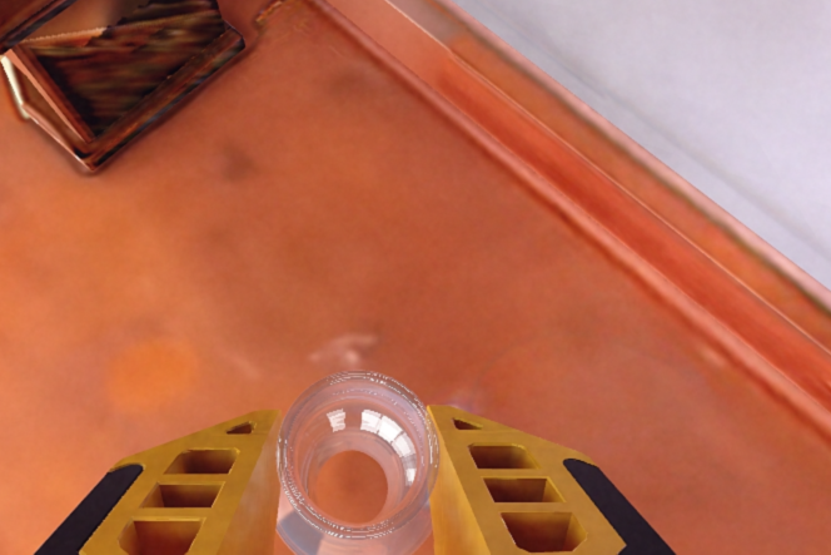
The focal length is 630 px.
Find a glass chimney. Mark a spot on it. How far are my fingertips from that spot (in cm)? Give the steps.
Where the fingertips would meet: pixel (355, 430), depth: about 14.2 cm
Glass chimney: pixel (304, 449), depth: about 19.1 cm
Forward = object depth - fingertip depth = 19.1 - 14.2 = 4.9 cm
Right of the fingertips: about -1.6 cm
Down from the fingertips: about 1.9 cm
Total distance = sqrt(forward^2 + right^2 + down^2) = sqrt(4.9^2 + (-1.6)^2 + 1.9^2) = 5.5 cm
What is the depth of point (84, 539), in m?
0.089
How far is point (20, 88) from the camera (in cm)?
26.9
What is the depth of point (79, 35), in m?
0.220
